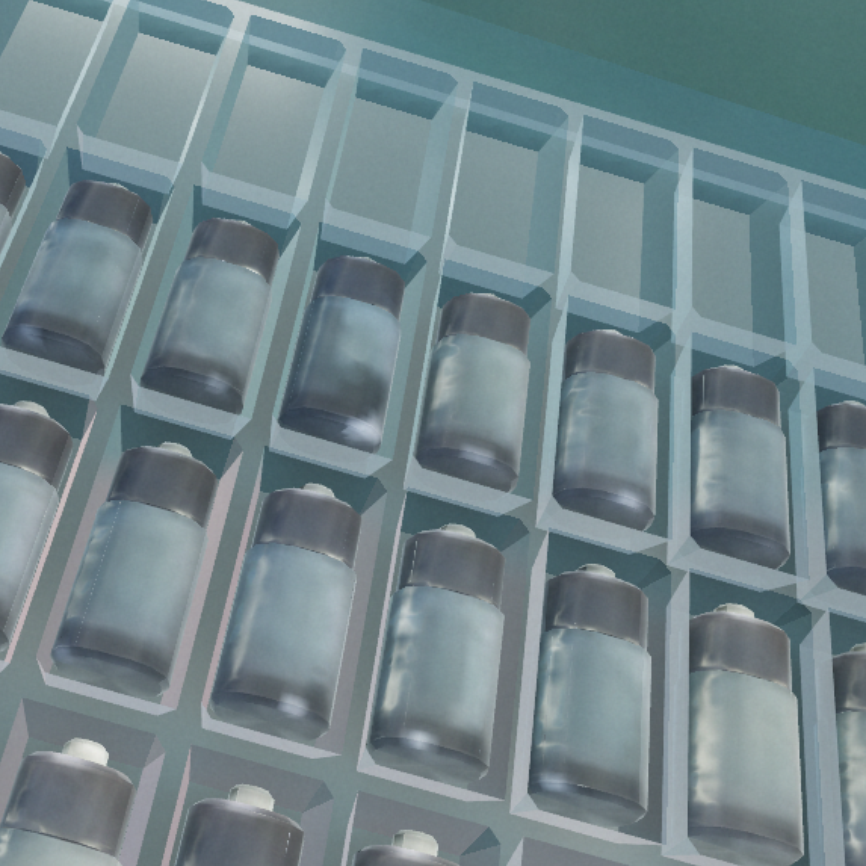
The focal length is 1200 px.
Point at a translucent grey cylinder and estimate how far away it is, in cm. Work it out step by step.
Pixel: (120, 629)
Endpoints: (84, 550), (197, 582)
Size in the image = √((197 − 84)² + (582 − 550)²) = 117 px
Actual size ≈ 1.2 cm
Distance = focal length × actual size / size in the image = 1200 × 1.2 / 117 = 12.3 cm
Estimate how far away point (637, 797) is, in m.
0.118
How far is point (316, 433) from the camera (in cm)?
13.8
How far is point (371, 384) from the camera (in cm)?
13.8
